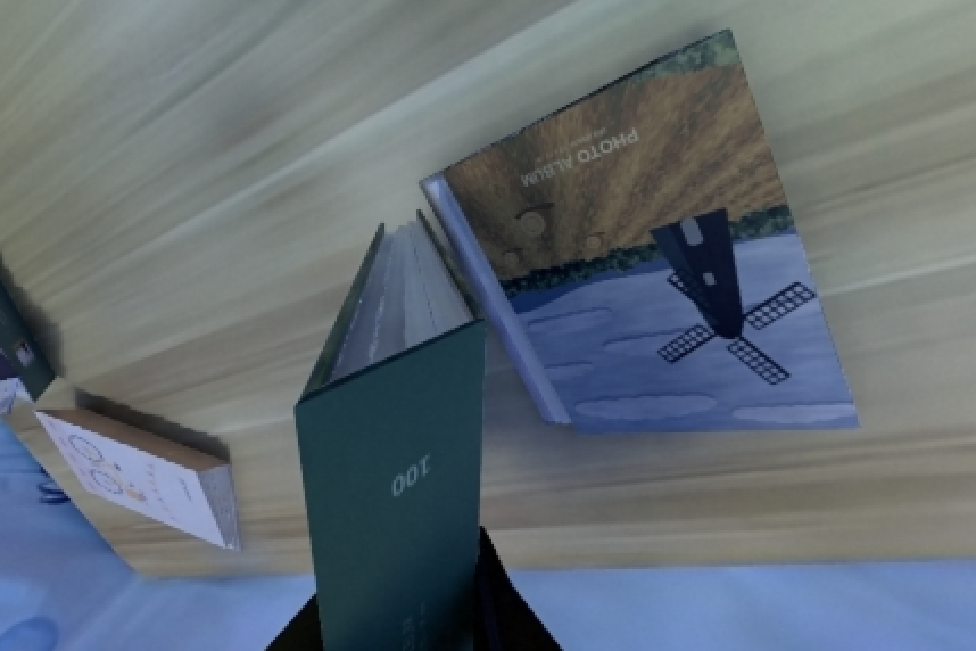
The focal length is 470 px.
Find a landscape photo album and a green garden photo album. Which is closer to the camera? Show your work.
Landscape photo album: pixel (688, 285), depth: about 20.6 cm
Green garden photo album: pixel (385, 522), depth: about 9.9 cm
Comparison: 9.9 < 20.6
Closer: green garden photo album
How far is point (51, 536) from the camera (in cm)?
55.2
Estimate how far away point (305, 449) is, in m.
0.078
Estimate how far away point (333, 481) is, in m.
0.085
